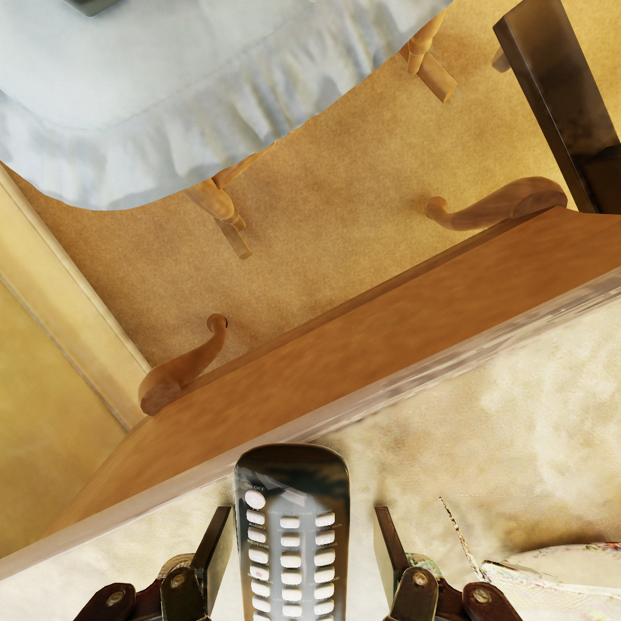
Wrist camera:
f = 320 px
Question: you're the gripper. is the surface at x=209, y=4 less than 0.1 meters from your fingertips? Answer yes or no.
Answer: no

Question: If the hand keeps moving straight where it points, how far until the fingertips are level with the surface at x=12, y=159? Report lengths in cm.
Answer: 6.4

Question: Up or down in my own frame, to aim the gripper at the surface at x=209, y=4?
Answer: up

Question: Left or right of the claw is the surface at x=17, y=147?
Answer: left

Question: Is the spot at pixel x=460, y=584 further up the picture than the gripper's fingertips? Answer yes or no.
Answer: no

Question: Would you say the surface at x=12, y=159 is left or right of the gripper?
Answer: left

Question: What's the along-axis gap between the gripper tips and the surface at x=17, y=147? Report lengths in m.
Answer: 0.059

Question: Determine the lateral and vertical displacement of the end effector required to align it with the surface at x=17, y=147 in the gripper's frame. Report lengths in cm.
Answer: left by 19.3 and up by 21.2

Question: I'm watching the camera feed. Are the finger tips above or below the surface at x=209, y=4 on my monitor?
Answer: below

